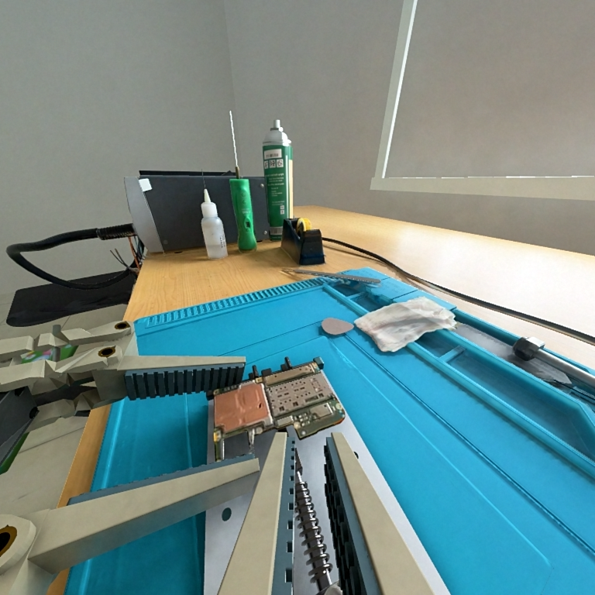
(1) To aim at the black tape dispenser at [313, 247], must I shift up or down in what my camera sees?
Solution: Up.
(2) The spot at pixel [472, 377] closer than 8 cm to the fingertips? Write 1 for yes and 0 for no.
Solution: 0
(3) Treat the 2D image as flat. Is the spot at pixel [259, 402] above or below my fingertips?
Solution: Above.
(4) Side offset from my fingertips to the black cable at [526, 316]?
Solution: 21.2 cm right.
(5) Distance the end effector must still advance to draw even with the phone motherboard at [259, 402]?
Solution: 3.8 cm.
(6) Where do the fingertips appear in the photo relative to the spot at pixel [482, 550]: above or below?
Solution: Above.
